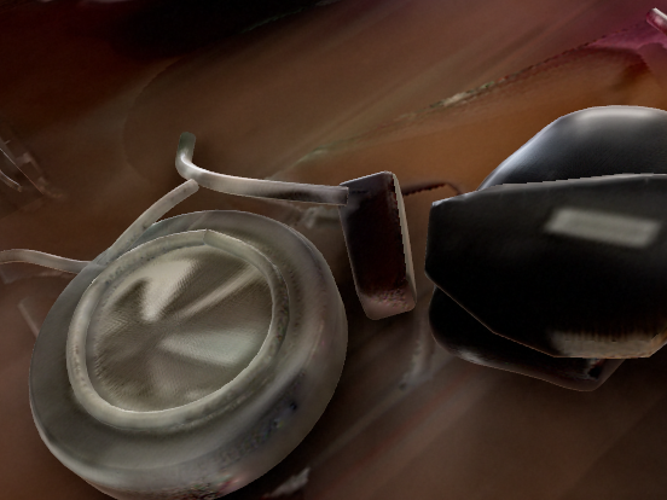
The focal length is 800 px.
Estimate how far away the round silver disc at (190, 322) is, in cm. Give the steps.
Actual size ≈ 9.0 cm
Opposite edges: (33, 421), (401, 192)
Apparent size = √((401 − 33)² + (421 − 192)²) = 433 px
Depth = focal length × actual size ÷ apparent size = 800 × 9.0 ÷ 433 = 16.6 cm
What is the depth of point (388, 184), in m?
0.191
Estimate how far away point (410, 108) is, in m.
0.227
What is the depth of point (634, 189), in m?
0.142
